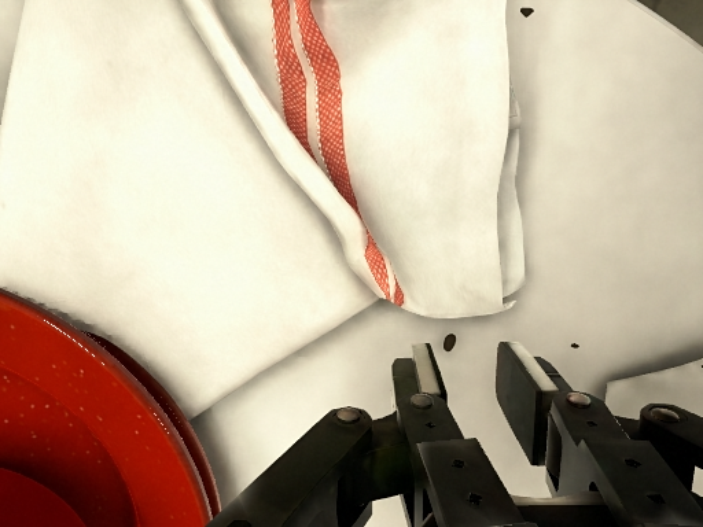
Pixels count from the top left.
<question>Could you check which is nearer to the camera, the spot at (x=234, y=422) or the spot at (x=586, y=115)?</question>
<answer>The spot at (x=586, y=115)</answer>
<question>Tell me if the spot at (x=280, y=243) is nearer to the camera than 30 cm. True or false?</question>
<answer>True</answer>
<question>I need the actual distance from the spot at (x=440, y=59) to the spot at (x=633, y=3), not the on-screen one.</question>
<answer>9 cm</answer>
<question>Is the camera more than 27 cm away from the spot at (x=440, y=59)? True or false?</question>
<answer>False</answer>
